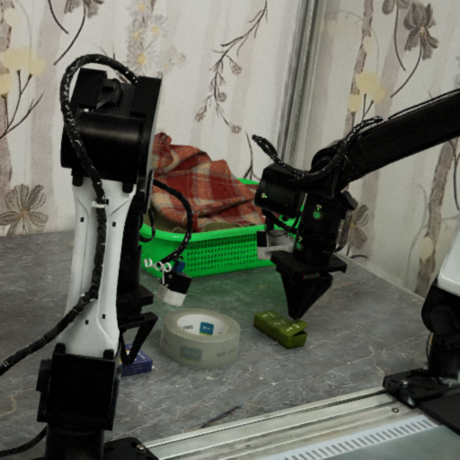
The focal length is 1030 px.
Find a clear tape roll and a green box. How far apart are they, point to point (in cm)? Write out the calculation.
Clear tape roll: pixel (182, 334), depth ~ 147.8 cm
Green box: pixel (291, 331), depth ~ 157.7 cm
Gap in the image plane ~ 16.2 cm
Depth gap = 157.7 - 147.8 = 9.9 cm
Distance = sqrt(gap in the image plane**2 + depth gap**2) = sqrt(16.2**2 + 9.9**2) = 19.0 cm
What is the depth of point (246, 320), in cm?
165.9
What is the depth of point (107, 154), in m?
1.059
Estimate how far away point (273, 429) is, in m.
1.342
